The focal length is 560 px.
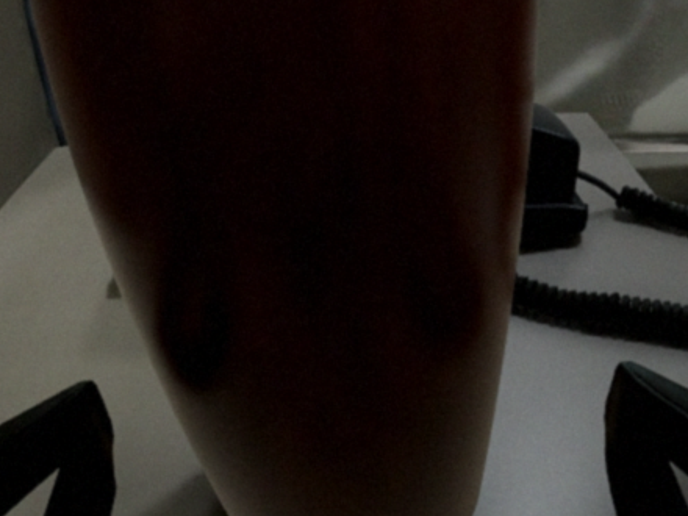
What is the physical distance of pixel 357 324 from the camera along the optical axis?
0.068 m

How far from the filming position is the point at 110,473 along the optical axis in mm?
96

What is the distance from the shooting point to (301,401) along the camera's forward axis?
7.5 centimetres

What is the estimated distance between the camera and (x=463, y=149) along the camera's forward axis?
0.060 meters

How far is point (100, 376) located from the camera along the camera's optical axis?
0.194 metres

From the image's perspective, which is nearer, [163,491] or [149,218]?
[149,218]

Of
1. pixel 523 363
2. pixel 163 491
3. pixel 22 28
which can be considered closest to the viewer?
pixel 163 491

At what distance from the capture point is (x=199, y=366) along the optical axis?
7.6cm

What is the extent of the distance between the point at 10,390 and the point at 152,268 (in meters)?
0.169

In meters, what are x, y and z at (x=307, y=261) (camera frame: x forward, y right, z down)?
(0.061, -0.004, 0.000)

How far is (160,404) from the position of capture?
18.2 centimetres

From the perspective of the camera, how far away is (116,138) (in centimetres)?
5.6

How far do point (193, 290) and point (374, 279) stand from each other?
22 mm

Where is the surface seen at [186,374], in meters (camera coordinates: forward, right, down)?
(0.080, -0.023, 0.017)

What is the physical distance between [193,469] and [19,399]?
8.1 cm

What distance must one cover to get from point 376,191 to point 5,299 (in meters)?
0.242

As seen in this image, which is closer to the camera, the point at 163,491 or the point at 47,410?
the point at 47,410
